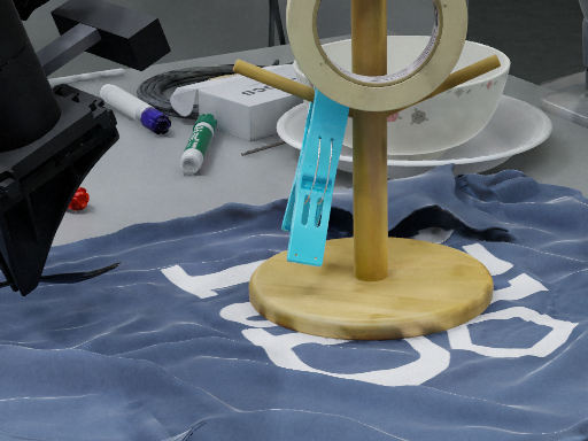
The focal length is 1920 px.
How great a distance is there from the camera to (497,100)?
1557mm

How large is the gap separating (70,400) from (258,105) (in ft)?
1.79

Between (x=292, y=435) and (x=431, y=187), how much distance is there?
399 mm

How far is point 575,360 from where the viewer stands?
117.5cm

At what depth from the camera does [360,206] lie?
1.27 meters

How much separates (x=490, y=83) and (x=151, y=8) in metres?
1.05

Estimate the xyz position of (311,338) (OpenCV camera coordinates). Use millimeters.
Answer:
(11, 75, 1227)

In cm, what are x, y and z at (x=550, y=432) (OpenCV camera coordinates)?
(14.6, 12.1, 109.4)

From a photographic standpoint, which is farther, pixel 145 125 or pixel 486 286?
pixel 145 125

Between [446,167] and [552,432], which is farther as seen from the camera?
[446,167]

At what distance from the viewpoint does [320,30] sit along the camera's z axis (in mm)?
2640

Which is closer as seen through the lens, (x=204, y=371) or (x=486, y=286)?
(x=204, y=371)

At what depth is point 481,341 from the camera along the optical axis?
121.6cm

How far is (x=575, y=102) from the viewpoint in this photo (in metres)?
1.70

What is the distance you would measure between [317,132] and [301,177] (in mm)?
32

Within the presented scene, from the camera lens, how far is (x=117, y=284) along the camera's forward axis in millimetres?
1327

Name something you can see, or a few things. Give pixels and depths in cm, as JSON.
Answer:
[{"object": "thin white rod", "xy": [69, 79], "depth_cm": 182.9}, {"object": "white marker", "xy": [116, 100], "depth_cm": 172.7}, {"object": "masking tape", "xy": [451, 22], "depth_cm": 119.7}, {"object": "green marker", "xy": [194, 151], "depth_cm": 156.2}, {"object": "wooden mug tree", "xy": [393, 299], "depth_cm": 125.3}, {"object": "light blue clamp", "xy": [326, 156], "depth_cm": 124.9}]

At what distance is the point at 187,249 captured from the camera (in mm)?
1389
